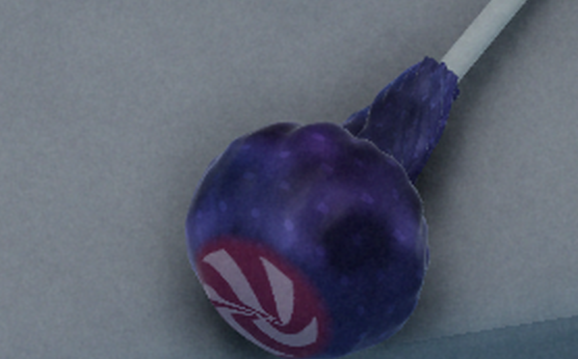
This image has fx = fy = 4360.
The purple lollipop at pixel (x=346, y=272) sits 19 in from the camera.
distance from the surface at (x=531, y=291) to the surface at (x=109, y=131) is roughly 2 in
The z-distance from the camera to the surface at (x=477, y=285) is 20 in.
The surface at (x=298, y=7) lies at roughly 21 in from the camera.
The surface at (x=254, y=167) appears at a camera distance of 19 in.
